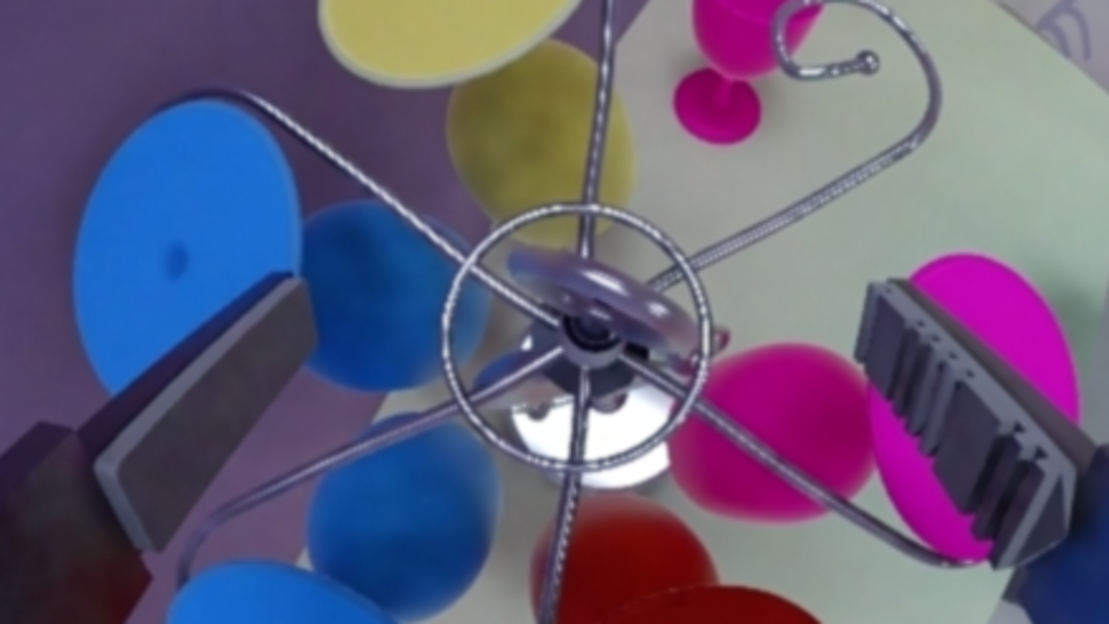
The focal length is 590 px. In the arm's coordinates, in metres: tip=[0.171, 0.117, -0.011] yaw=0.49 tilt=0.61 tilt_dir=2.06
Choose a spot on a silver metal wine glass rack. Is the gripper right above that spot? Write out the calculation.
Silver metal wine glass rack: at (567, 425)
Spot straight below the gripper: (588, 334)
Error right in the image ≈ -0.021 m
Error up in the image ≈ -0.020 m
Image right, in the arm's axes = (cos(yaw), sin(yaw)) = (cos(0.49), sin(0.49)) = (0.882, 0.471)
Image up, in the arm's axes = (-sin(yaw), cos(yaw)) = (-0.471, 0.882)
Move = error right · image right + error up · image up = -0.021 · (0.882, 0.471) + (-0.020) · (-0.471, 0.882) = (-0.009, -0.028) m
New position = tip + move = (0.171, 0.117) + (-0.009, -0.028) = (0.162, 0.089) m
Distance to move = √((-0.009)² + (-0.028)²) = 0.029 m
Lined up (within 0.02 m)? 0.029 ≥ 0.02, so no
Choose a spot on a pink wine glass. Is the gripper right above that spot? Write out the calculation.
Pink wine glass: at (731, 39)
Spot straight below the gripper: (588, 334)
Error right in the image ≈ 0.079 m
Error up in the image ≈ 0.205 m
Image right, in the arm's axes = (cos(yaw), sin(yaw)) = (cos(0.49), sin(0.49)) = (0.882, 0.471)
Image up, in the arm's axes = (-sin(yaw), cos(yaw)) = (-0.471, 0.882)
Move = error right · image right + error up · image up = 0.079 · (0.882, 0.471) + 0.205 · (-0.471, 0.882) = (-0.027, 0.218) m
New position = tip + move = (0.171, 0.117) + (-0.027, 0.218) = (0.144, 0.335) m
Distance to move = √((-0.027)² + 0.218²) = 0.220 m
Lined up (within 0.02 m)? 0.220 ≥ 0.02, so no
